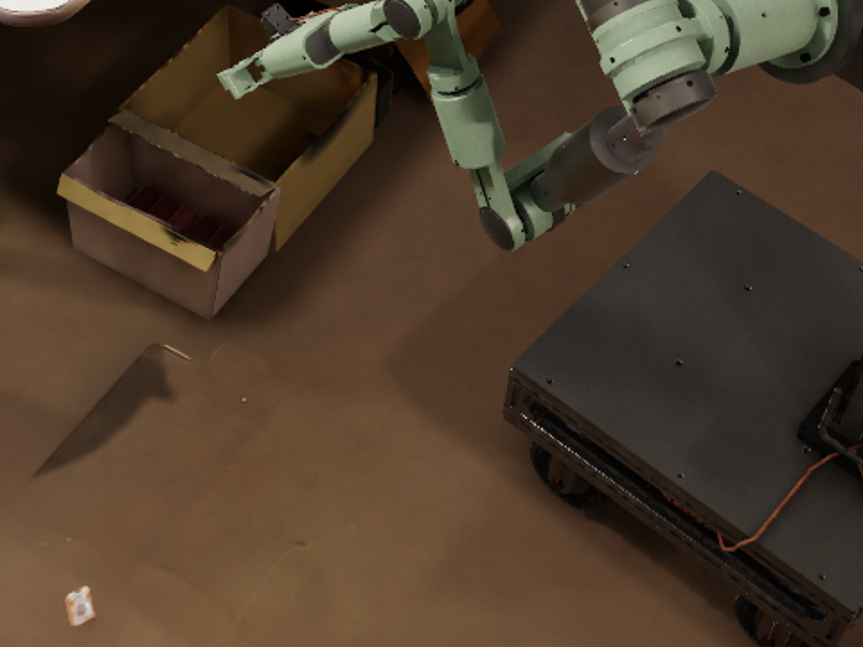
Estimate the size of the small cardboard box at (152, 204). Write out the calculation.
Actual size ~ 36.5 cm
Opposite edges: (73, 162), (260, 262)
Size in pixels = sqrt((260 - 73)**2 + (262 - 162)**2) = 212 px
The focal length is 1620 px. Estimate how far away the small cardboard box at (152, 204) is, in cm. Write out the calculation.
Depth = focal length * actual size / size in pixels = 1620 * 36.5 / 212 = 278.9 cm
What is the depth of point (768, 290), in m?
2.47
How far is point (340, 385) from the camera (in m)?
2.73
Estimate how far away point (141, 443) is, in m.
2.63
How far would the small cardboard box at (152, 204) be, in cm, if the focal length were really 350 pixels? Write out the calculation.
Depth = focal length * actual size / size in pixels = 350 * 36.5 / 212 = 60.3 cm
